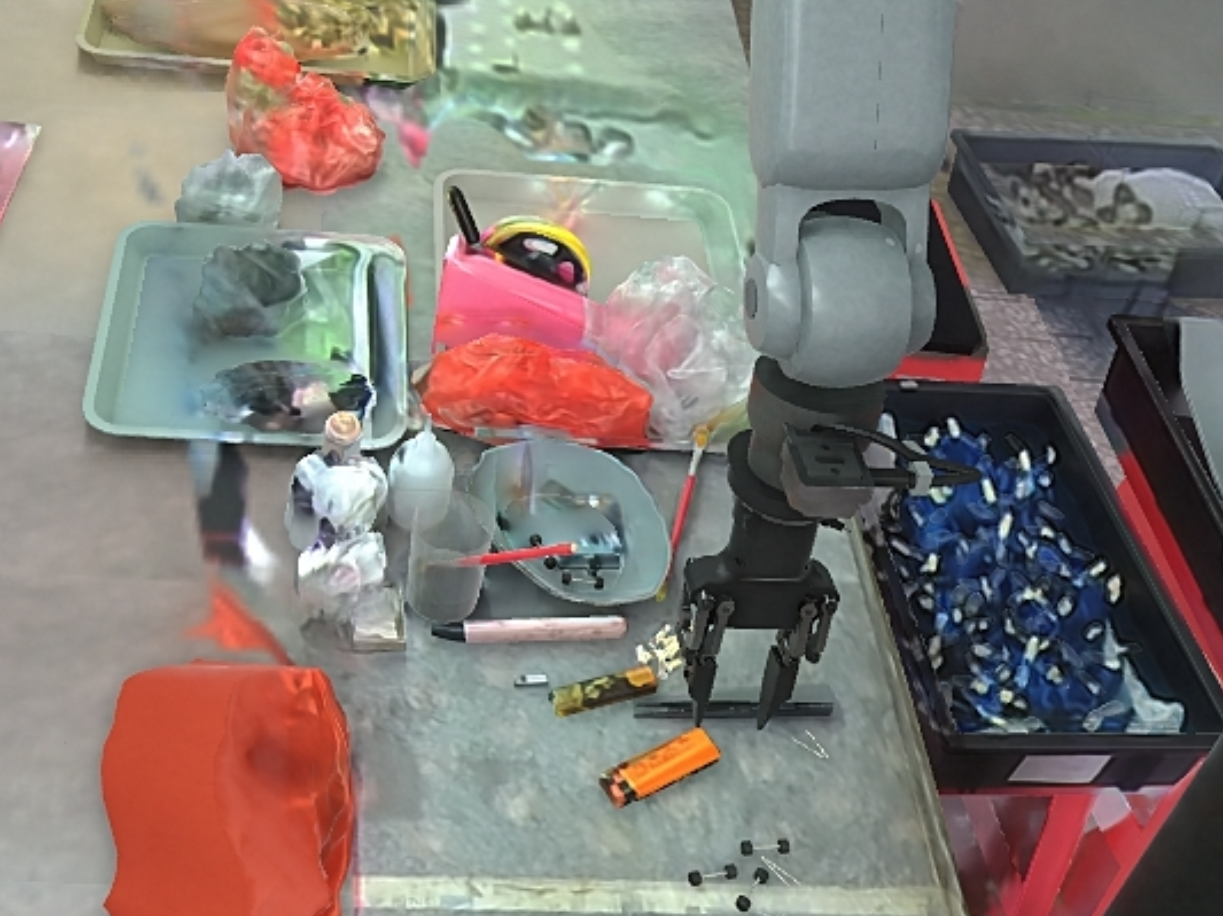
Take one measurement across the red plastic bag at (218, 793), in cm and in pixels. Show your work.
Physical size: about 15.2 cm
Opposite edges: (103, 793), (355, 793)
Size in the image = 355 - 103 = 252 px
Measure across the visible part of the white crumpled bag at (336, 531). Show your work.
Physical size: about 12.0 cm
Opposite edges: (336, 449), (336, 622)
Size in the image = 622 - 449 = 173 px
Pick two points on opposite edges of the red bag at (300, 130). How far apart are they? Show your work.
Physical size: about 15.9 cm
Opposite edges: (229, 69), (361, 183)
Size in the image = sqrt((361 - 229)^2 + (183 - 69)^2) = 174 px
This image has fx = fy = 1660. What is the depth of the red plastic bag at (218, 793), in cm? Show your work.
Distance from the camera = focal length * physical size / size in the image = 1660 * 15.2 / 252 = 100.1 cm
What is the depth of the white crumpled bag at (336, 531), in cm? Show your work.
Distance from the camera = focal length * physical size / size in the image = 1660 * 12.0 / 173 = 115.1 cm
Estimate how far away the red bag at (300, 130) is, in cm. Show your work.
Distance from the camera = focal length * physical size / size in the image = 1660 * 15.9 / 174 = 151.7 cm
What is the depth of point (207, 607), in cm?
113.6
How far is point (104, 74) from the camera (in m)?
1.63
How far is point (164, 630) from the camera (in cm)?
111.7
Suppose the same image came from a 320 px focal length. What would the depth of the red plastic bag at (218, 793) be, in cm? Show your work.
Distance from the camera = focal length * physical size / size in the image = 320 * 15.2 / 252 = 19.3 cm
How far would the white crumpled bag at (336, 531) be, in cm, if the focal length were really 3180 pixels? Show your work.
Distance from the camera = focal length * physical size / size in the image = 3180 * 12.0 / 173 = 220.6 cm
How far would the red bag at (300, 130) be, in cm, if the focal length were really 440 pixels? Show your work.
Distance from the camera = focal length * physical size / size in the image = 440 * 15.9 / 174 = 40.2 cm
